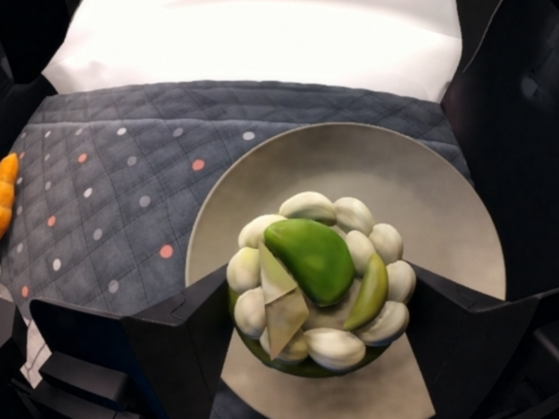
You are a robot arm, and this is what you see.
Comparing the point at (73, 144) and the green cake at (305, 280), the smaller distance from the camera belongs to the green cake at (305, 280).
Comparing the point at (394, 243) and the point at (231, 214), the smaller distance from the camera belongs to the point at (394, 243).
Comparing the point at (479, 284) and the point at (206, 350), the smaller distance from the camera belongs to the point at (206, 350).
